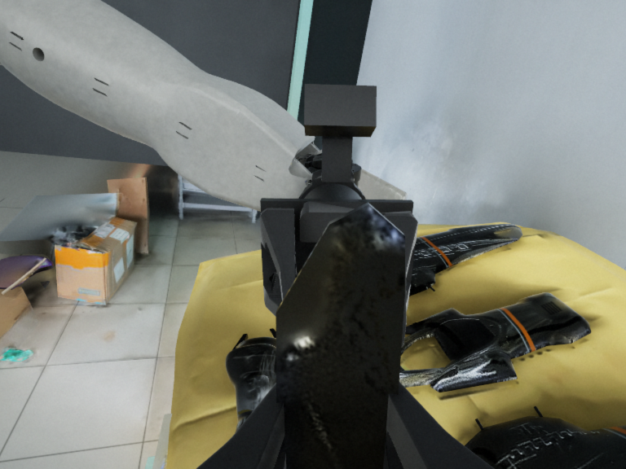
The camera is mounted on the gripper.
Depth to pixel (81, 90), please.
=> About 32.8 cm.
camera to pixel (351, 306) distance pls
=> About 8.0 cm.
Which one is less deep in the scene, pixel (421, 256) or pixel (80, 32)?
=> Pixel (80, 32).
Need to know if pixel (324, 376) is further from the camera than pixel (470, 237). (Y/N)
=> N.
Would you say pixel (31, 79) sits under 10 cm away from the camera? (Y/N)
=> N.
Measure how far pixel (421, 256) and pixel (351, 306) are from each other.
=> About 47.9 cm.
